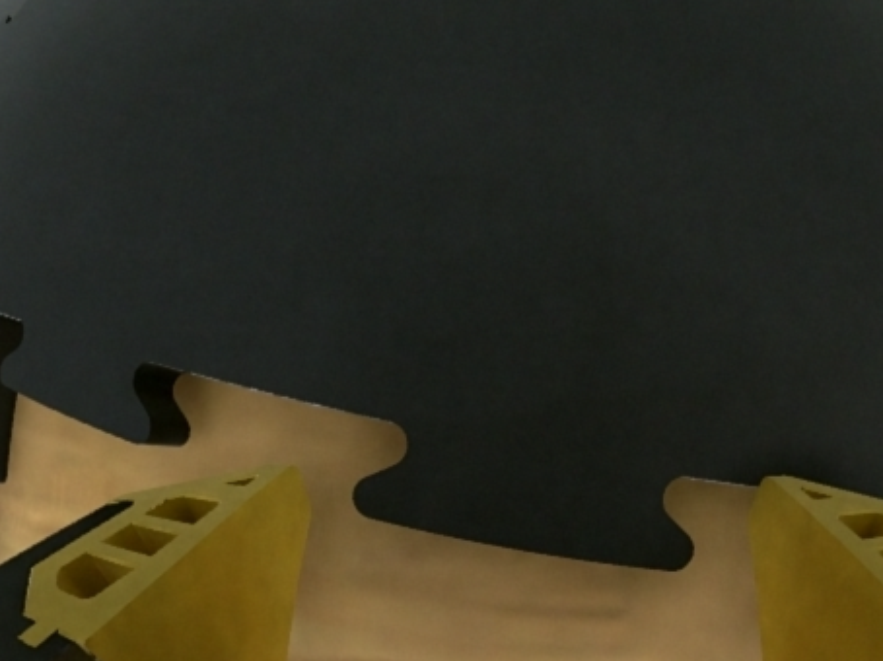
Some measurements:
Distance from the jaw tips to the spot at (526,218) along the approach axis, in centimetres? 3.5
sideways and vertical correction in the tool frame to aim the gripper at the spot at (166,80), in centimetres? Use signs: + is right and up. -10.8, 8.6
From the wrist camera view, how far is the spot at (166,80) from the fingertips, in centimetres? 15.2
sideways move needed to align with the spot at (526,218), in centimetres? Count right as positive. -0.2
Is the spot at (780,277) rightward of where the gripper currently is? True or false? true
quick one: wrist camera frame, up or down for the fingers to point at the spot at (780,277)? up
